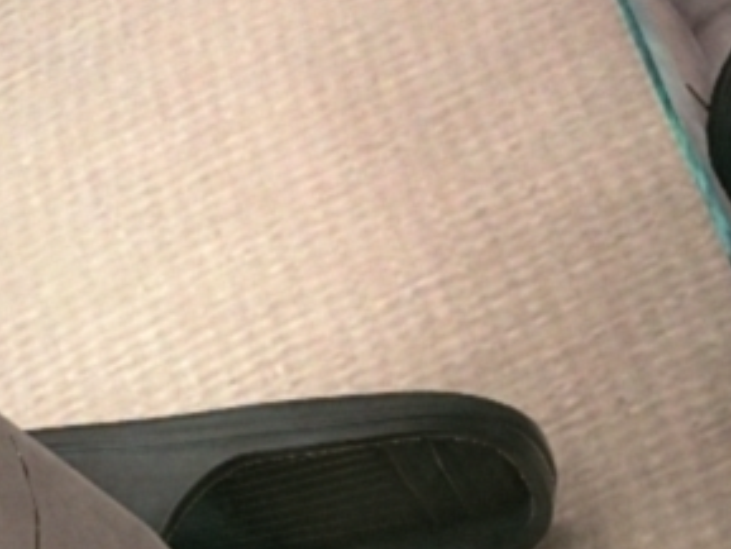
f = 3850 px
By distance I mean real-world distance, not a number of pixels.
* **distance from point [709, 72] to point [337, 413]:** 0.22 meters
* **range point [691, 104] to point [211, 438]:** 0.21 meters
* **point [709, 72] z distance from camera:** 1.43 meters
